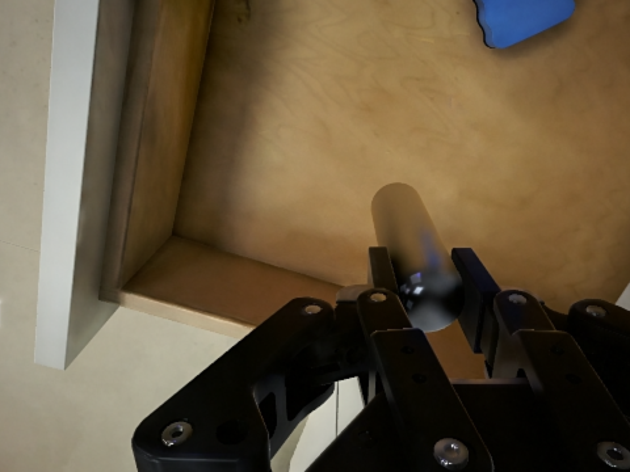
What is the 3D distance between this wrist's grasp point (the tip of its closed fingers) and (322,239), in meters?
0.20

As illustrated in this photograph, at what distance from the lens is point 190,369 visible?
52.33 inches

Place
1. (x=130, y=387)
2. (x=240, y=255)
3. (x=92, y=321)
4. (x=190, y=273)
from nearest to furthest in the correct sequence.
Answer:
(x=92, y=321) < (x=190, y=273) < (x=240, y=255) < (x=130, y=387)

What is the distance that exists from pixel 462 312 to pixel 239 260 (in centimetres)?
24.7

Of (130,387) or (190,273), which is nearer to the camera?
(190,273)

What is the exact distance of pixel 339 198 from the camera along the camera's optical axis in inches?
13.74

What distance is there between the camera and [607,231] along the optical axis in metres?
0.34

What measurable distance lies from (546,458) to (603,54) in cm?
31.5

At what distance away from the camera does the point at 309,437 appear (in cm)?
114.3

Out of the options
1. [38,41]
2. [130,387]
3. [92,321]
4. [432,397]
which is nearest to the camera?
[432,397]

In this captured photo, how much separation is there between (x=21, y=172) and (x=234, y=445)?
50.01 inches

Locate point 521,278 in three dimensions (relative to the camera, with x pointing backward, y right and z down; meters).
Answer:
(-0.365, 0.174, 0.036)

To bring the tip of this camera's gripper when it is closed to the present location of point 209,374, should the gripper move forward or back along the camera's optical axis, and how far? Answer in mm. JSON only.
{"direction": "back", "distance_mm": 74}

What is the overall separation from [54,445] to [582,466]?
1807 millimetres

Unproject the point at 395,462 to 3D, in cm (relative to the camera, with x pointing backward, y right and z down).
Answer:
(-7.5, 1.4, 3.9)

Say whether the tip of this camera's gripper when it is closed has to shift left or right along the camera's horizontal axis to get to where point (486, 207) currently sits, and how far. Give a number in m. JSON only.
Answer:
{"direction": "right", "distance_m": 0.096}

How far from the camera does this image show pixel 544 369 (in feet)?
0.28

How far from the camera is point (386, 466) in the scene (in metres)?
0.07

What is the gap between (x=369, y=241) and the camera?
362mm

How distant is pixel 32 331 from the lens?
131.2 centimetres

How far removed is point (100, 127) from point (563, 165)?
31.1 centimetres

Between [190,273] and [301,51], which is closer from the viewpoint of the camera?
[301,51]

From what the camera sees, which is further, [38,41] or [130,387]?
[130,387]

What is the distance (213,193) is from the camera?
0.35 m

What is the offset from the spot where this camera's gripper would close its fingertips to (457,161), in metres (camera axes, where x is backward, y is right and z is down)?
(-0.163, 0.069, -0.069)

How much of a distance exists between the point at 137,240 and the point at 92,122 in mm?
96

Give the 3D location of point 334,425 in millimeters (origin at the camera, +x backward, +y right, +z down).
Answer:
(-915, 40, 392)
